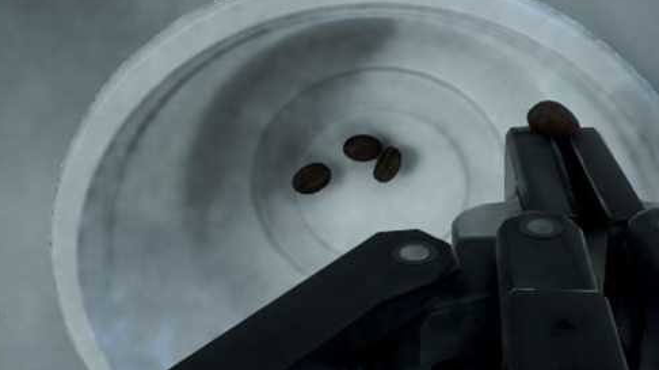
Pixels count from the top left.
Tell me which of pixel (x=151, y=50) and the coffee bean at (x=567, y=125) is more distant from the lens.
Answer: The farther one is pixel (x=151, y=50).
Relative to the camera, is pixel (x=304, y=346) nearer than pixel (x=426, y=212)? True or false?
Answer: true
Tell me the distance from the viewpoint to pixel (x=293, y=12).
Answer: 18.0 centimeters.
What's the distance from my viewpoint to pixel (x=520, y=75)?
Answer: Close to 23.0 centimeters.
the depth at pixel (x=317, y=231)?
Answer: 26.4 centimeters or so.
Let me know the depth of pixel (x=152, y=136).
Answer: Roughly 21.3 centimeters.
